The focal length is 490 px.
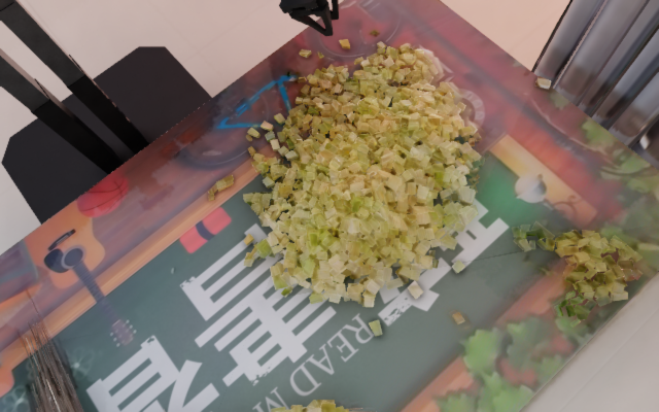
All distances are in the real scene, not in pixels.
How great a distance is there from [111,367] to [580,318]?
68.4 centimetres

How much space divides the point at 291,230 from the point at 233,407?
0.269 meters

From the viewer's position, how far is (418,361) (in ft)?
2.259

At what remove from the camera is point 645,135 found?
101.0 cm

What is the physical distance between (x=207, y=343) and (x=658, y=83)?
0.910 m

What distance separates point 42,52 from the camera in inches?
39.28

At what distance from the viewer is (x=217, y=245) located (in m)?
0.778

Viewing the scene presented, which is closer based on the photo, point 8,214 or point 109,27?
point 8,214

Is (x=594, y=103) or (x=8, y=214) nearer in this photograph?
(x=594, y=103)

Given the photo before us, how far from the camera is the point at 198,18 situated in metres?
1.915

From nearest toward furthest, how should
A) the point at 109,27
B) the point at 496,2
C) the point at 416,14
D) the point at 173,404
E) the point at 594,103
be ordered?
1. the point at 173,404
2. the point at 416,14
3. the point at 594,103
4. the point at 496,2
5. the point at 109,27

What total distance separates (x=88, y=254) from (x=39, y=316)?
0.116 meters

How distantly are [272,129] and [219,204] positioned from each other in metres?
0.159

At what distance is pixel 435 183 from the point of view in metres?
0.757

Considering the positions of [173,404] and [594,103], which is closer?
[173,404]

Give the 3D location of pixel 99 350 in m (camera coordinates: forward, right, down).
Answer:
(0.735, -0.348, 0.219)

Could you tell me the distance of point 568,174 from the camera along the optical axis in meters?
0.767

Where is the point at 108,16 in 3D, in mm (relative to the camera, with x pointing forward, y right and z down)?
(1959, -891, -763)

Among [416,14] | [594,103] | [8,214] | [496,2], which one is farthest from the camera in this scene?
[496,2]

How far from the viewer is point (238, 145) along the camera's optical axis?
2.754ft

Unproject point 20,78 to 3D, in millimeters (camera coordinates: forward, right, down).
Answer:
(1006, -641, -264)

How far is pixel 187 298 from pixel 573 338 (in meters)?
0.567

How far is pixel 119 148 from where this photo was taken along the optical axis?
1.437 m
